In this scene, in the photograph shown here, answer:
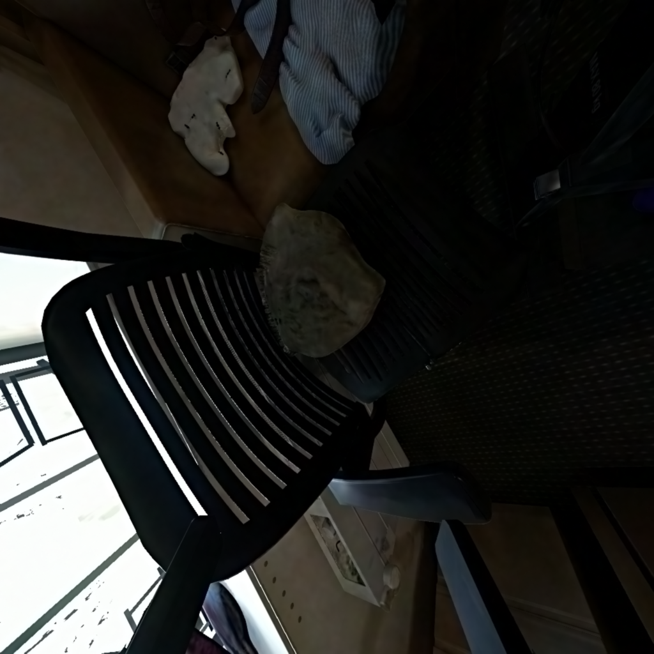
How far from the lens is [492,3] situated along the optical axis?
1.222ft

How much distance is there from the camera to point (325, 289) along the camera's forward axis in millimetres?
384

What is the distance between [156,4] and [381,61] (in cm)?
57.7

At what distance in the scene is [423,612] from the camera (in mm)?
717

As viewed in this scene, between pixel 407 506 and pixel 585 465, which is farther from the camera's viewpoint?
pixel 585 465

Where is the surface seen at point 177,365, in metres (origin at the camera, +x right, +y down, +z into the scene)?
(-0.252, 0.064, 0.334)

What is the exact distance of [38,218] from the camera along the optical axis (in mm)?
447

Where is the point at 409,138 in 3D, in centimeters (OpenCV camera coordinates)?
(13.9, -31.9, 33.6)

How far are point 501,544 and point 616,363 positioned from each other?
0.706m

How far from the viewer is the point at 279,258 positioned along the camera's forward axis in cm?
42.7

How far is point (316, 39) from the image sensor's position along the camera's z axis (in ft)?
1.104

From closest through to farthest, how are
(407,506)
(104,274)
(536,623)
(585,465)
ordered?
(407,506), (104,274), (536,623), (585,465)

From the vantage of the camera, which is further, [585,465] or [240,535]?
[585,465]

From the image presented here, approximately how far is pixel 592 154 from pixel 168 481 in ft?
1.652

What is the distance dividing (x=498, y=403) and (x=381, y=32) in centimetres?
101.2

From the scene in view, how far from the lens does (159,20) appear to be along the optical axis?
46.5cm

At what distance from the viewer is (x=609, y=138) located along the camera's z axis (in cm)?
10.7
